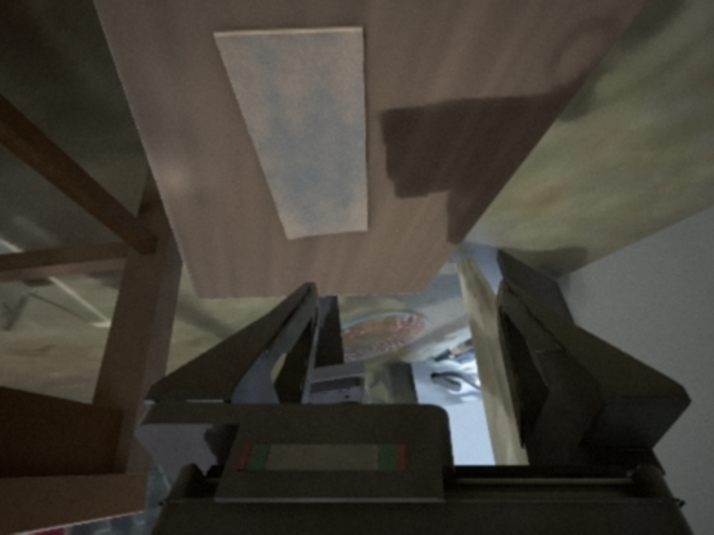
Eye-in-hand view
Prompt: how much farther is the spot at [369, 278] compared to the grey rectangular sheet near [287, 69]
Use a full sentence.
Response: Behind the grey rectangular sheet near [287, 69], at a greater camera distance, sits the spot at [369, 278], by 20.3 centimetres.

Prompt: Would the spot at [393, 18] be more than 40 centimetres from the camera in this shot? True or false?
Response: False.

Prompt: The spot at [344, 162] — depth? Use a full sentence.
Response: The scene depth at the spot at [344, 162] is 23.1 centimetres.

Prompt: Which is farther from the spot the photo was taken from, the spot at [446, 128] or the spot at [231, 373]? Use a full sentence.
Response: Of the spot at [446, 128] and the spot at [231, 373], the one sitting further away is the spot at [446, 128].

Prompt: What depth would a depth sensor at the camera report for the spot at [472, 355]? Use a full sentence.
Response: The z-distance from the camera to the spot at [472, 355] is 174.6 centimetres.

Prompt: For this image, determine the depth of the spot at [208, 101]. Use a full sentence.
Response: The spot at [208, 101] appears at a camera distance of 19.4 centimetres.

